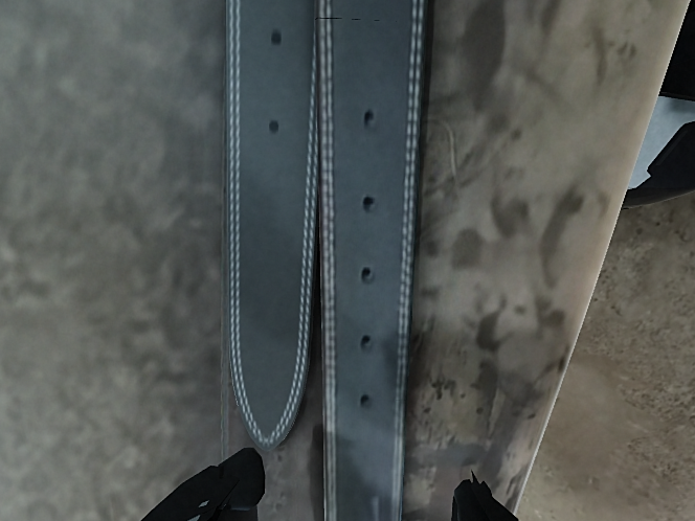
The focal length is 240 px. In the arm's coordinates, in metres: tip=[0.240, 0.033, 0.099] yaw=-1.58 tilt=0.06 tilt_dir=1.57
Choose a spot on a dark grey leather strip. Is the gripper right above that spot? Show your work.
Dark grey leather strip: at (366, 392)
Spot straight below the gripper: (359, 455)
Offset right in the image: about 0.003 m
Offset up in the image: about 0.029 m
Image right, in the arm's axes = (cos(yaw), sin(yaw)) = (cos(-1.58), sin(-1.58)) = (-0.009, -1.000)
Image up, in the arm's axes = (-sin(yaw), cos(yaw)) = (1.000, -0.009)
Move = offset right * image right + offset up * image up = 0.003 * (-0.009, -1.000) + 0.029 * (1.000, -0.009) = (0.029, -0.003) m
Target = tip + move = (0.240, 0.033) + (0.029, -0.003) = (0.269, 0.030) m
Length of the move = sqrt(0.029^2 + (-0.003)^2) = 0.029 m
Lined up (within 0.02 m)? 0.029 >= 0.02, so no
